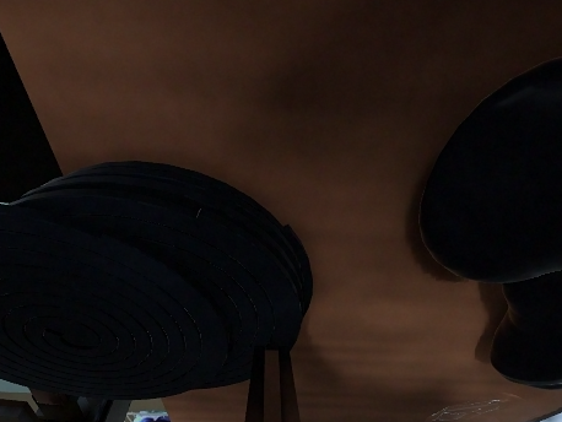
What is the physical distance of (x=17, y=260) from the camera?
7.2 centimetres

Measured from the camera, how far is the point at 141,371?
0.361 feet

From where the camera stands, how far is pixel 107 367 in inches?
4.23

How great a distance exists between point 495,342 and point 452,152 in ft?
0.389

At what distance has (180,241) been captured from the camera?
0.076 meters

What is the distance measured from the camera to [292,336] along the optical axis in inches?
4.15

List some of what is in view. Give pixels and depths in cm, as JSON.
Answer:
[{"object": "black ridged disc", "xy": [108, 323], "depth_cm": 9.0}, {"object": "clear plastic wrapper", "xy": [484, 411], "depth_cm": 17.5}, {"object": "black round coil", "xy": [157, 190], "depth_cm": 7.2}]

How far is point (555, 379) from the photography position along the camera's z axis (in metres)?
0.115

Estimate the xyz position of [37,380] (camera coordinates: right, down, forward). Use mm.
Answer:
(-113, 79, 113)

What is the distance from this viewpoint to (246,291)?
0.089 m

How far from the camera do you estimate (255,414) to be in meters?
0.070

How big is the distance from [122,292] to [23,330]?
4.9 centimetres

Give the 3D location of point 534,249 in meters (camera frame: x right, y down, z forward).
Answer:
(0.065, 0.010, 0.072)

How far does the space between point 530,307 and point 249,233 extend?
0.106m

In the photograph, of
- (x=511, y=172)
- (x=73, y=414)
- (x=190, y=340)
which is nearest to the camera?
(x=511, y=172)

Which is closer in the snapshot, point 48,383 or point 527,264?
point 527,264

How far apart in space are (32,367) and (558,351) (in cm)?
21.8

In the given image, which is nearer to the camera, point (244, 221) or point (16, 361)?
point (244, 221)
